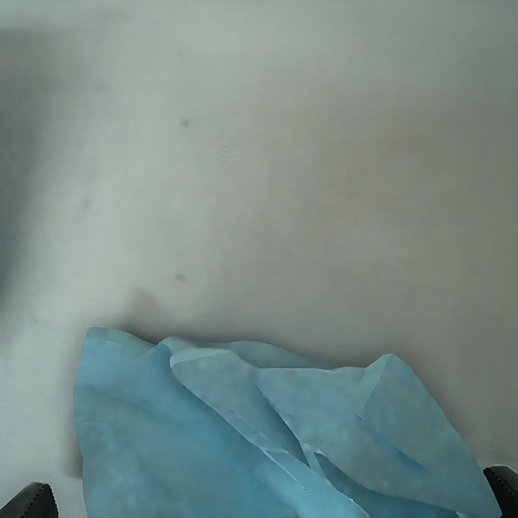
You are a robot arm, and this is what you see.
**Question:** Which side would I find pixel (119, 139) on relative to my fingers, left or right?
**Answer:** From the hand's current position, pixel (119, 139) is to the left.

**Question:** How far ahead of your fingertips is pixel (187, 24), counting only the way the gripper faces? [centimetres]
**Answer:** Counting only the direction the gripper points, pixel (187, 24) is ahead of the jaw tips by 4.5 cm.

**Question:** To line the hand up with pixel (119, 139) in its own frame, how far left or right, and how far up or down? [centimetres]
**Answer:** The alignment correction needed for pixel (119, 139) in gripper coordinates is 3.2 cm left and 7.0 cm up.

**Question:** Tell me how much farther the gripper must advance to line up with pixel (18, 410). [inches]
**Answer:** The forward offset of pixel (18, 410) from the gripper's fingertips along the approach axis is 0.6 in.

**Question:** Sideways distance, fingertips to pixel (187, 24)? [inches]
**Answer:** Measured sideways from the fingers, the position of pixel (187, 24) is 0.6 in left.

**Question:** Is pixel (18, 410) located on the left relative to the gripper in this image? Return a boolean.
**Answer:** True

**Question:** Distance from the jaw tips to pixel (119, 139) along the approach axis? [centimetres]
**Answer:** Moving straight along its axis, the tool tip reaches the level of pixel (119, 139) after 3.7 cm.

